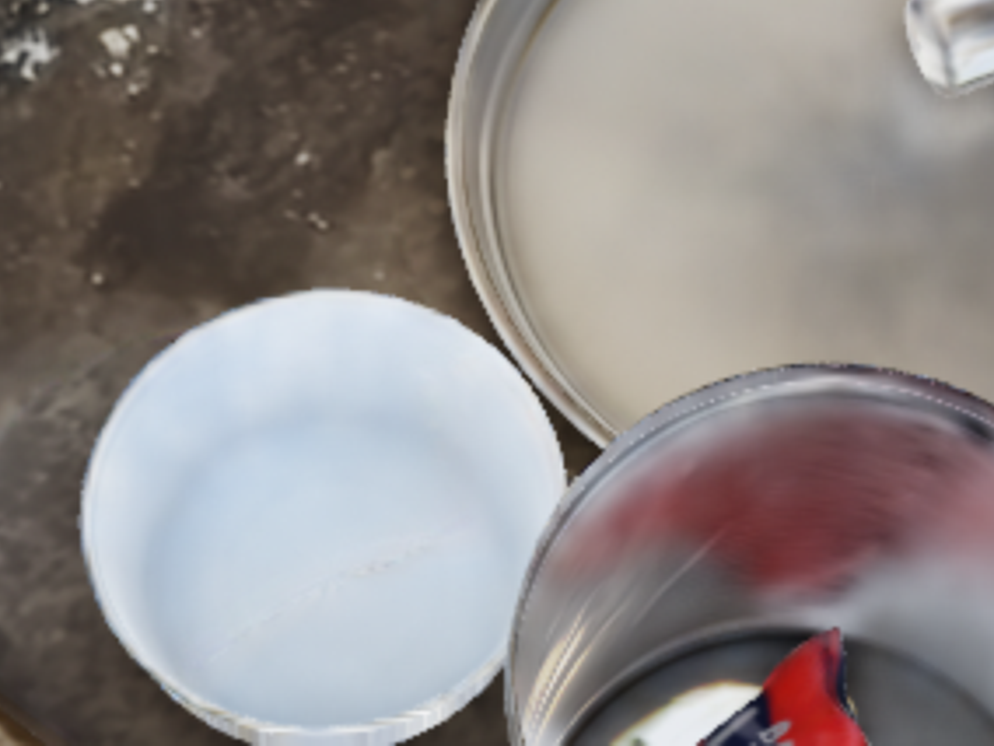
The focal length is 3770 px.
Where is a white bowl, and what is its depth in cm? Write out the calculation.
Position in the image: (243, 467)
Edges: (233, 735), (391, 297)
Apparent span = sqrt((391 - 233)**2 + (735 - 297)**2) = 466 px
True span ~ 14.7 cm
Depth = focal length * true span / apparent span = 3770 * 14.7 / 466 = 118.9 cm
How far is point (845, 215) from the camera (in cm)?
124.7
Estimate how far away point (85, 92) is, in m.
1.251
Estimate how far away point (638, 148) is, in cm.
125.3
